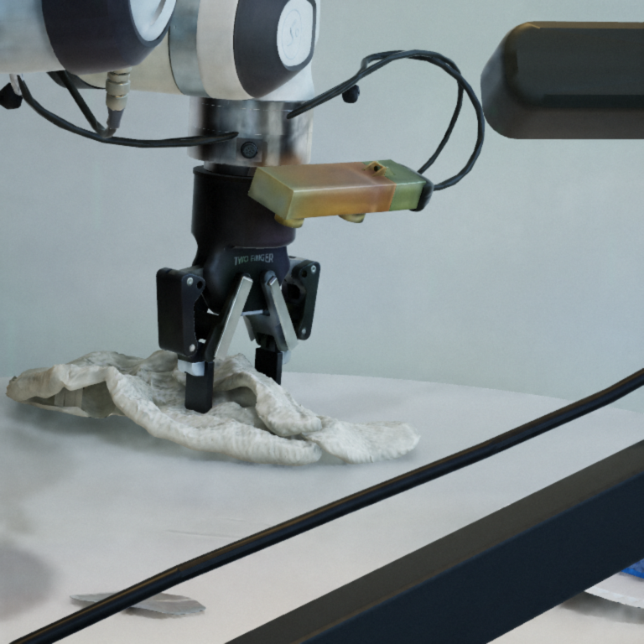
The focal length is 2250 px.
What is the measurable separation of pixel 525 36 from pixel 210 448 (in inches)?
34.66

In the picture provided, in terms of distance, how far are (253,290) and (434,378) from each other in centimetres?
48.2

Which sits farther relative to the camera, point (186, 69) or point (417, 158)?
point (417, 158)

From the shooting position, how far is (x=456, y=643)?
25.53 inches

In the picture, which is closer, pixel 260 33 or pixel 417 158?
pixel 260 33

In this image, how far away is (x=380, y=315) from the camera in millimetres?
2062

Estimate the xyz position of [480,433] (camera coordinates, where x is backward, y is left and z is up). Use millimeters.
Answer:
(-1670, -118, -83)

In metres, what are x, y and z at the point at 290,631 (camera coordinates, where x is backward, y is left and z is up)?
(-0.610, 0.009, -0.084)

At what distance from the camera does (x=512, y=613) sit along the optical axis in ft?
2.180

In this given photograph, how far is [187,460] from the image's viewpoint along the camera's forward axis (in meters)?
1.555

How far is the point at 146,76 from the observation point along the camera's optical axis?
4.859 ft

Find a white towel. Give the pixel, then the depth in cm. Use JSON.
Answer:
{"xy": [242, 398], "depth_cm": 160.9}

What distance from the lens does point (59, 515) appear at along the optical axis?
1413 millimetres

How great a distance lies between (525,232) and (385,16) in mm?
230

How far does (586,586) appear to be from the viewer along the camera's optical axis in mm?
687

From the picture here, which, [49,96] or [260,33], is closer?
[260,33]

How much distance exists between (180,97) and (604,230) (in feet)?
1.344

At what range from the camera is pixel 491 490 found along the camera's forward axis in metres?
1.521
